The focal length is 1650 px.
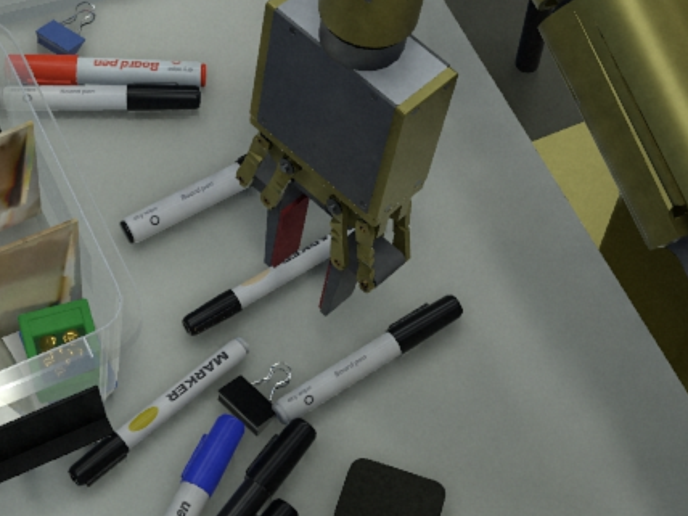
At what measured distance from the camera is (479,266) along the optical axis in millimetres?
1057

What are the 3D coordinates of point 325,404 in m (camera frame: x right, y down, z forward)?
(-0.011, 0.089, 1.009)

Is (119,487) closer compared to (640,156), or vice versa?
(640,156)

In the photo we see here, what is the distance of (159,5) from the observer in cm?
114.2

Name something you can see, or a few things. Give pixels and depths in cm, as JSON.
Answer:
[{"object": "black binder clip", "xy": [251, 413], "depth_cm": 99.0}]

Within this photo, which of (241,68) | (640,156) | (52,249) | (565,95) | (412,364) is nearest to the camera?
(640,156)

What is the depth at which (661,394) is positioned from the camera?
102.0 cm

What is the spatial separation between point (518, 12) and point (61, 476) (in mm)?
1227

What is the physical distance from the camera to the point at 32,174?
1.01 metres

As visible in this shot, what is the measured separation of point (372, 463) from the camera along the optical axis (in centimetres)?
97.1

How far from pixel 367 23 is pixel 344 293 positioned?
0.782 feet

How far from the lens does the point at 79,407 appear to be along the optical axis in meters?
0.91

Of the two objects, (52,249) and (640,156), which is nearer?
(640,156)

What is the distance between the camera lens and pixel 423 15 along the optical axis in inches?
45.14

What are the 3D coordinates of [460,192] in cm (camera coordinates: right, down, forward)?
(7.6, -4.3, 108.2)

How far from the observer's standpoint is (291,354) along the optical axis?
40.30 inches

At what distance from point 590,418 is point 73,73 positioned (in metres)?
0.41

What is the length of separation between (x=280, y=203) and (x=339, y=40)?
16.6cm
